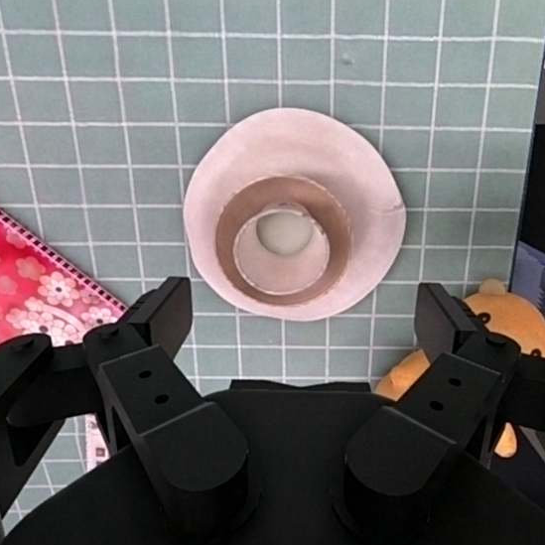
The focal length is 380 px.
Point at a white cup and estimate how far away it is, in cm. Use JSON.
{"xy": [293, 259], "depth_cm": 36.1}
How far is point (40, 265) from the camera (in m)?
0.377
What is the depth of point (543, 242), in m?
0.429
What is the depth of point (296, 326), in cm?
41.0
